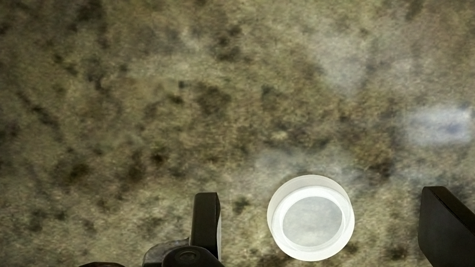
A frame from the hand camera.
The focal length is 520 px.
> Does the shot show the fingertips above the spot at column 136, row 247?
yes
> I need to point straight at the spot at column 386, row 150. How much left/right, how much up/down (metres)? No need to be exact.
0.03m right and 0.01m up
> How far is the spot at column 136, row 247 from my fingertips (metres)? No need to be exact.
about 0.07m
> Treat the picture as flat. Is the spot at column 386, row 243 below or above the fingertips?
below
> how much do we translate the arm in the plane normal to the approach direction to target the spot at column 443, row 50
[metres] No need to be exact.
0.05m right and 0.05m up
